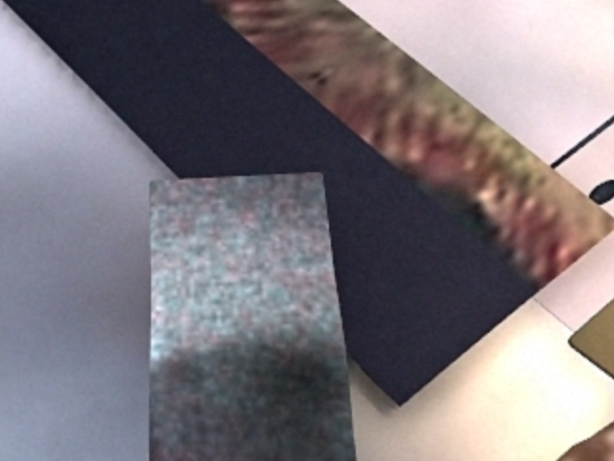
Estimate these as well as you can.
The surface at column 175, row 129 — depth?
258 mm
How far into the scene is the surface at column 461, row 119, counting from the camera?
257 mm
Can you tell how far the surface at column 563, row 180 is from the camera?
246 mm
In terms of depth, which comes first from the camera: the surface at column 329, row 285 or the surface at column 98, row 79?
The surface at column 329, row 285
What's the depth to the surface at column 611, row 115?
260 mm
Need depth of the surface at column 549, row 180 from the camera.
246 mm
